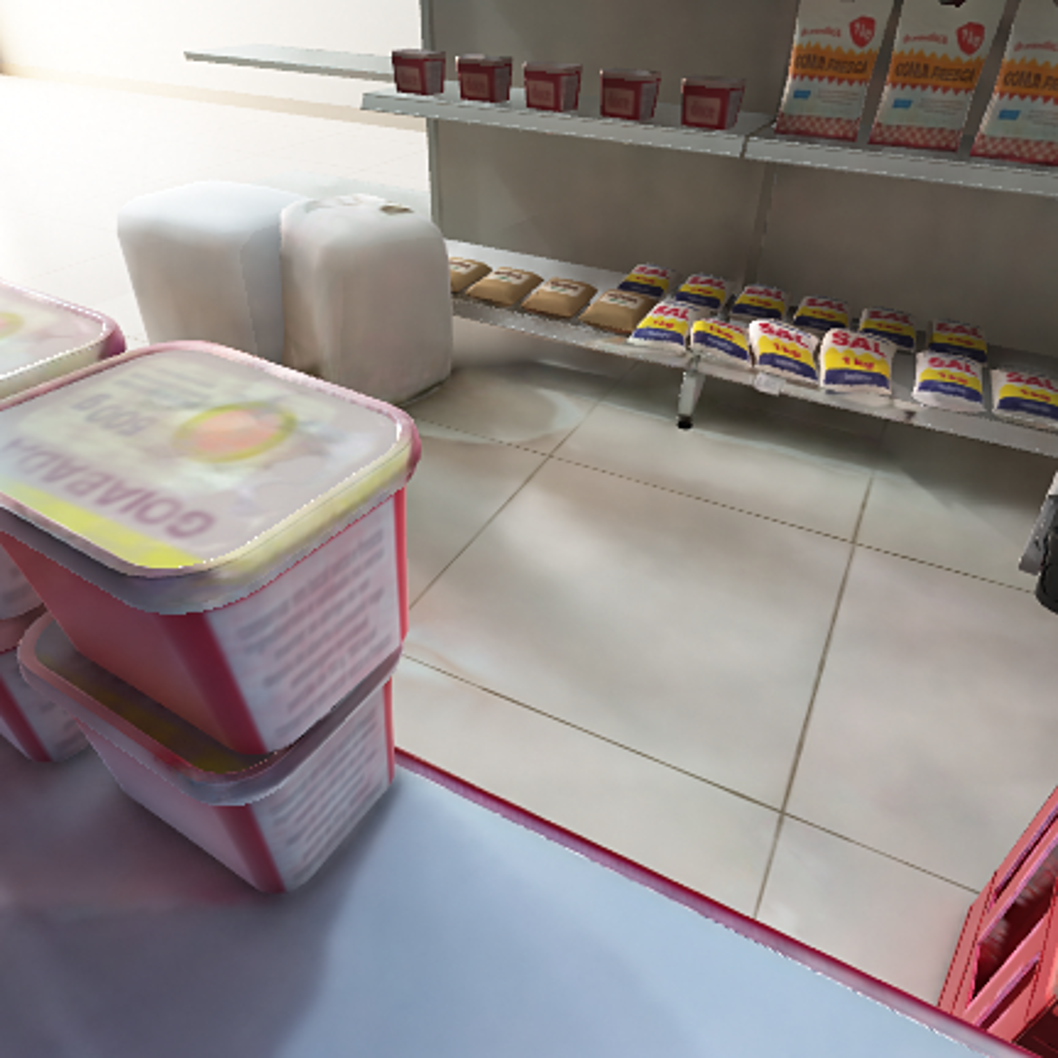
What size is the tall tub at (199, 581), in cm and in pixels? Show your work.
Actual size ≈ 12.5 cm
Edges: (93, 364), (369, 673)
Size in the image = √((369 - 93)² + (673 - 364)²) = 414 px
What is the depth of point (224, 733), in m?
0.212
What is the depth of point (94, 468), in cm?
19.1
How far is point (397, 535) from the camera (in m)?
0.221
